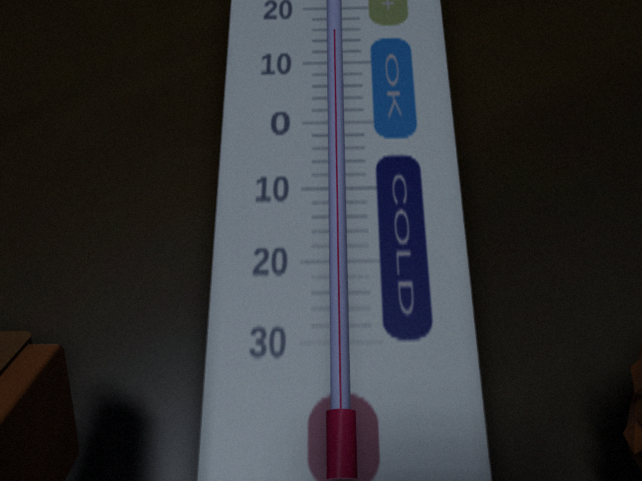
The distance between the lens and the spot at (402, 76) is 10 centimeters.
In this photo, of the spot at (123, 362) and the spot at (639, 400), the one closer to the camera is the spot at (639, 400).
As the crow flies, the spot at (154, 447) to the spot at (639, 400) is 5 centimeters.
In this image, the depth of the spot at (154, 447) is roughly 8 centimeters.
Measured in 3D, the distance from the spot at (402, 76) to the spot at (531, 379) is 4 centimeters.
